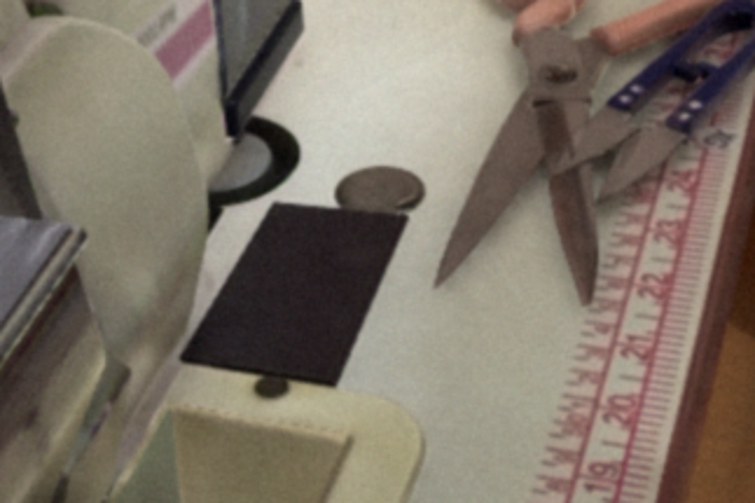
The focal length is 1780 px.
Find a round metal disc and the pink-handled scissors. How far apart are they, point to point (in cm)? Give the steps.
Round metal disc: at (358, 193), depth ≈ 51.0 cm
Pink-handled scissors: at (550, 85), depth ≈ 53.8 cm
Difference across the image ≈ 6.9 cm
Depth difference = 53.8 − 51.0 = 2.8 cm
Distance = √(difference across the image² + depth difference²) = √(6.9² + 2.8²) = 7.4 cm
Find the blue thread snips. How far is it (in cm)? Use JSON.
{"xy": [709, 97], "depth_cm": 52.4}
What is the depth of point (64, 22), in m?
0.399
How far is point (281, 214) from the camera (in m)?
0.505
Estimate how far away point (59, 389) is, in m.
0.327
